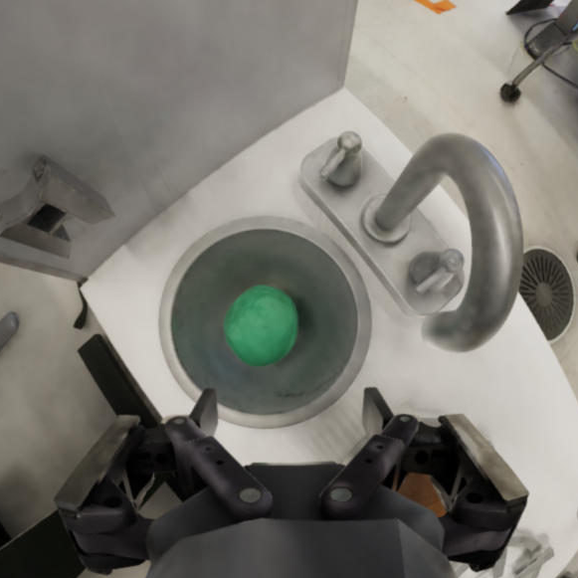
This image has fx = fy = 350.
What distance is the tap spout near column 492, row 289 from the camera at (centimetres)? 10.3 cm
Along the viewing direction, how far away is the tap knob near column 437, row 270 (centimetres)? 19.8 cm
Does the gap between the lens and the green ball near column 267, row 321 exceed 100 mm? Yes
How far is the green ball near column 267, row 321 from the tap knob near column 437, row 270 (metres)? 0.128 m
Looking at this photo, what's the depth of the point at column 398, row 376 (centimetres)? 25.2 cm
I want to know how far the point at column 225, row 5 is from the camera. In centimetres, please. 13.2 cm
